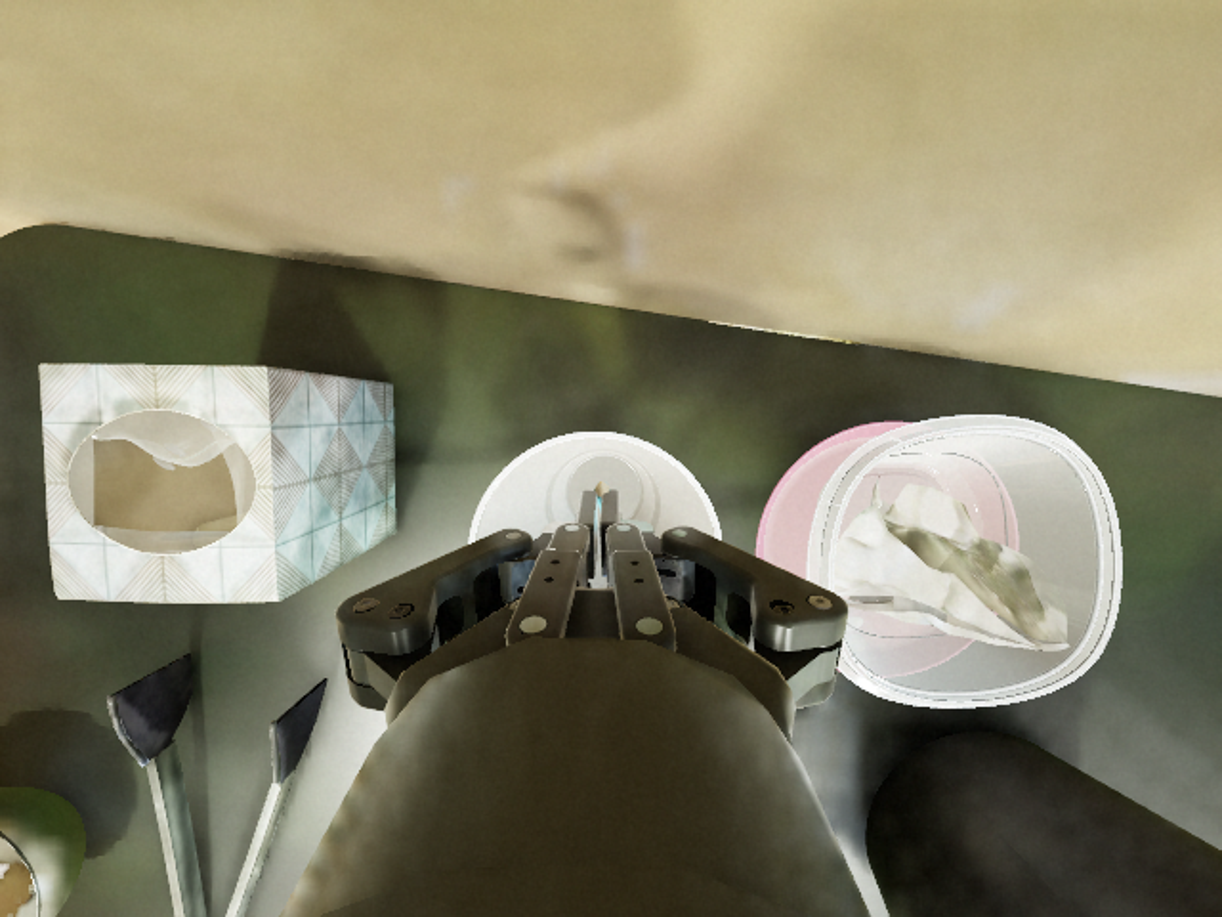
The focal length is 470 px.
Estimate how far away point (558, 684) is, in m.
0.06
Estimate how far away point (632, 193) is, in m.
0.17
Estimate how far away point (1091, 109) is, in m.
0.10
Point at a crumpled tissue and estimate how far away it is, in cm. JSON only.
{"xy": [883, 570], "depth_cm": 31.0}
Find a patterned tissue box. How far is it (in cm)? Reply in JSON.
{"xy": [308, 455], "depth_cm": 24.9}
